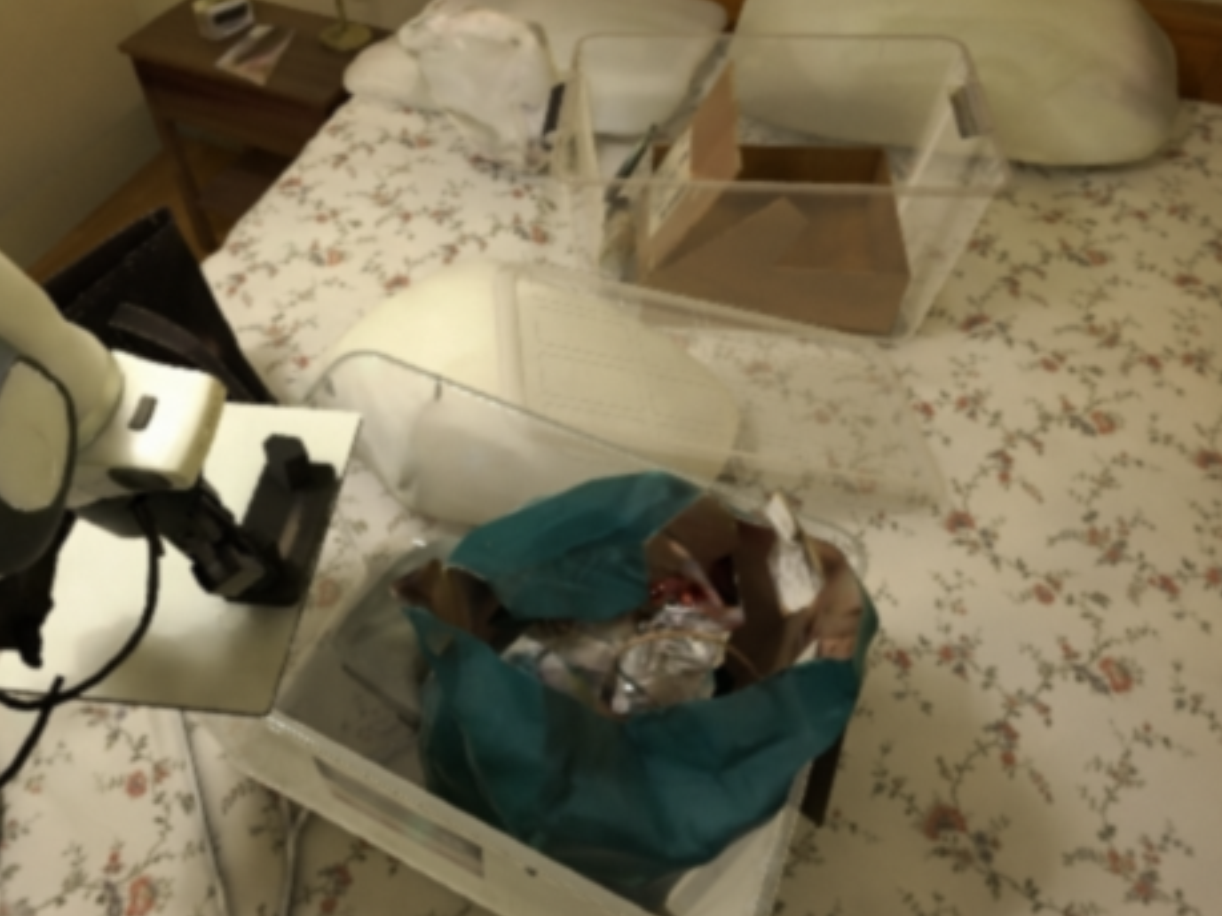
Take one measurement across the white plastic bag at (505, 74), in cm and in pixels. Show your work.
True size ≈ 19.4 cm
Endpoints: (446, 114), (550, 45)
Size in the image = √((550 − 446)² + (114 − 45)²) = 125 px
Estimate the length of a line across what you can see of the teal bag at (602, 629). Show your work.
True size ≈ 29.0 cm
Endpoints: (514, 511), (753, 830)
Size in the image = √((753 − 514)² + (830 − 511)²) = 399 px
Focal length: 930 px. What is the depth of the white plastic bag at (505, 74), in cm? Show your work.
Distance = focal length × true size ÷ size in the image = 930 × 19.4 ÷ 125 = 144.3 cm
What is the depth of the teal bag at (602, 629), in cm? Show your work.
Distance = focal length × true size ÷ size in the image = 930 × 29.0 ÷ 399 = 67.6 cm
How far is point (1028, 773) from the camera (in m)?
0.887
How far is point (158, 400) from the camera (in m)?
0.501
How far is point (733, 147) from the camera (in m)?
1.164
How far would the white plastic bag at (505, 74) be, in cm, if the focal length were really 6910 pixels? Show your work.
Distance = focal length × true size ÷ size in the image = 6910 × 19.4 ÷ 125 = 1072.4 cm
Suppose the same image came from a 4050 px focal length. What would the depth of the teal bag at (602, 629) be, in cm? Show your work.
Distance = focal length × true size ÷ size in the image = 4050 × 29.0 ÷ 399 = 294.4 cm
